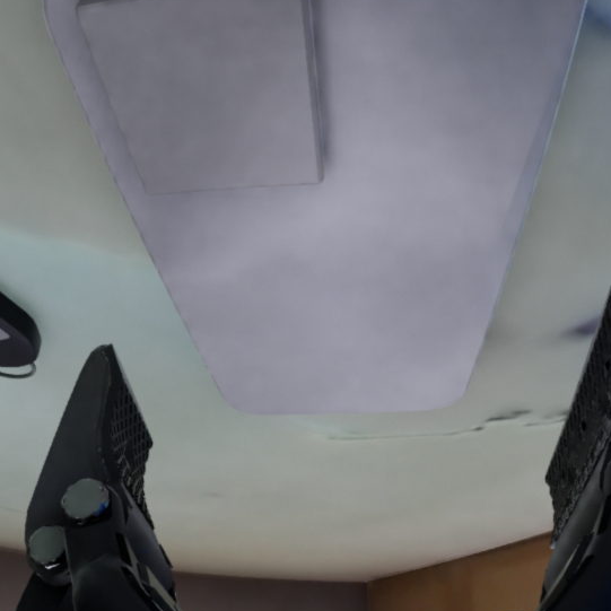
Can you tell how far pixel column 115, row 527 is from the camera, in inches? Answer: 3.2 inches.
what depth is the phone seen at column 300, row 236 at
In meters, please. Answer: 0.123 meters.
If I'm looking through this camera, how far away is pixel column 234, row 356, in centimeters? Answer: 17.0 centimeters.
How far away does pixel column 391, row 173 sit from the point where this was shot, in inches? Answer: 4.2 inches.
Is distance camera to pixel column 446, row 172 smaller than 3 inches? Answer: No.
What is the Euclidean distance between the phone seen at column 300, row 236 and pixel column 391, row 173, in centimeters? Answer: 2.5 centimeters.
